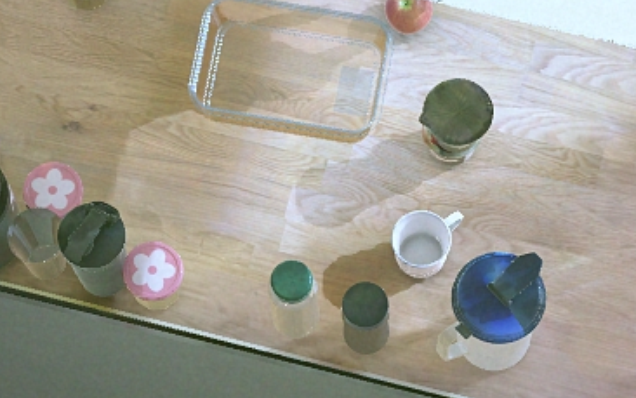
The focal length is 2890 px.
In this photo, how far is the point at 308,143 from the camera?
13.792 ft

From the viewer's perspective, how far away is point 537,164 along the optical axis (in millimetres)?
4186

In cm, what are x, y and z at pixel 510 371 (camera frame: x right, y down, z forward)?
(27.2, 24.4, 409.5)

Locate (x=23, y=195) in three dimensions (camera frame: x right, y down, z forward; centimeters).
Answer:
(-41.7, -0.5, 409.8)

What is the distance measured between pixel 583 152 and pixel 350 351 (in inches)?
17.71

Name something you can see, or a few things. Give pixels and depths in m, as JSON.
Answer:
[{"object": "pitcher", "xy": [473, 351], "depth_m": 4.026}, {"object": "clear container", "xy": [285, 94], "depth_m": 4.223}]

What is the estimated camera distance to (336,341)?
13.497 feet

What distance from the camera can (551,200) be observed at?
4.169m

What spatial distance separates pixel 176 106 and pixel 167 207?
15.4 centimetres

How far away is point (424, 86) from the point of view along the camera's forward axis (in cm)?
422.6

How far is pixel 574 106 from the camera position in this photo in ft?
13.815

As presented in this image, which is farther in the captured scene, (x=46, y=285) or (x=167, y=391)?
(x=167, y=391)

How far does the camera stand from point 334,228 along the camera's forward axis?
416.4 centimetres

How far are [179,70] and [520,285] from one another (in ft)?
2.175

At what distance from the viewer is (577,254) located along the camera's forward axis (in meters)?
4.144

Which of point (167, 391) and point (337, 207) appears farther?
point (167, 391)

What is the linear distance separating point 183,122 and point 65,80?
187 millimetres
